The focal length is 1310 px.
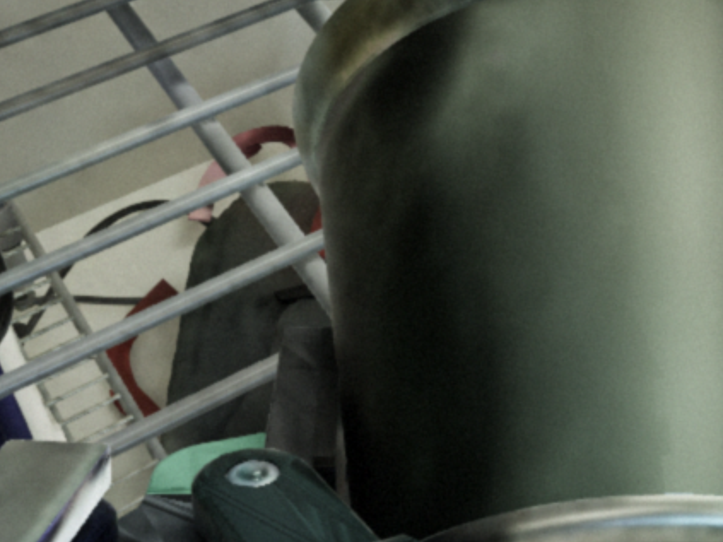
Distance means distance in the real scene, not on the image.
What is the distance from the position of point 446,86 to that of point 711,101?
0.03 metres

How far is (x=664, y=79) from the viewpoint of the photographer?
0.448 ft

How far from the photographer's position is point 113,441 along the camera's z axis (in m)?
0.21

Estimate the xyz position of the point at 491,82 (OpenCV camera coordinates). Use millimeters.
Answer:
(14, -20, 140)

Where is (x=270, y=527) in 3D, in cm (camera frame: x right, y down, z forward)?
(-0.8, 2.2, 11.4)

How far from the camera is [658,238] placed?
12.8 centimetres

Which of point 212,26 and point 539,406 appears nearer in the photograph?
point 539,406

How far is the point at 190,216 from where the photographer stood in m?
1.13

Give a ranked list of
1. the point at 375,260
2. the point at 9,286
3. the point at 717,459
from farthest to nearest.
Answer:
the point at 9,286 → the point at 375,260 → the point at 717,459

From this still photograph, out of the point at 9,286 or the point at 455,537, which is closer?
the point at 455,537

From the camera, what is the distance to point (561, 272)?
12.7 cm

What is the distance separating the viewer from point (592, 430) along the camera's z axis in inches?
4.70

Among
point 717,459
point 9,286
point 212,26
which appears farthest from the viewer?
point 212,26

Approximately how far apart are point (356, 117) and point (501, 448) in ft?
0.16

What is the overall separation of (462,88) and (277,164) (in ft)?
0.35

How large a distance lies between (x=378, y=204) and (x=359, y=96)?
0.02 metres

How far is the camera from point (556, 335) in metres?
0.12

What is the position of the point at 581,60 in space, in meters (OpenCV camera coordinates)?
(0.023, -0.022, 0.138)

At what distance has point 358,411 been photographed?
5.55 inches

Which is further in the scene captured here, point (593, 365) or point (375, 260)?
point (375, 260)

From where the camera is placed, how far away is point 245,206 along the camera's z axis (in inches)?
41.17

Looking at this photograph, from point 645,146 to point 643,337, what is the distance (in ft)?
0.07
